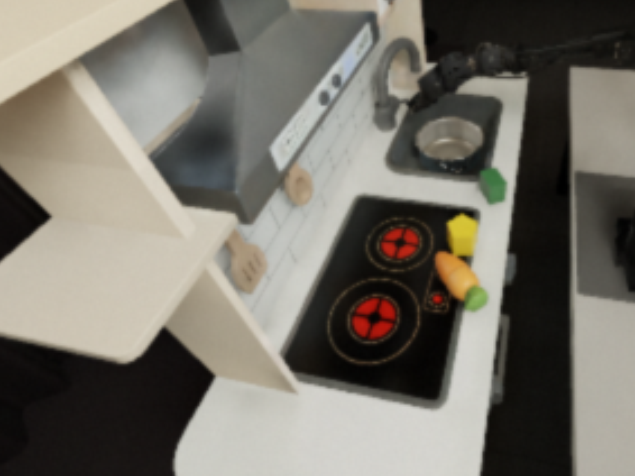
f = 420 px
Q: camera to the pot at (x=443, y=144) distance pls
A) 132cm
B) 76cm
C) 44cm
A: B)
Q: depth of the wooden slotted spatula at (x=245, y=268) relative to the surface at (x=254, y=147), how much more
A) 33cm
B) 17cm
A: B)
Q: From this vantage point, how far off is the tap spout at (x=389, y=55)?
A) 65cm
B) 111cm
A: A)
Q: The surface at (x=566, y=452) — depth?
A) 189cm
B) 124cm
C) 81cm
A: C)
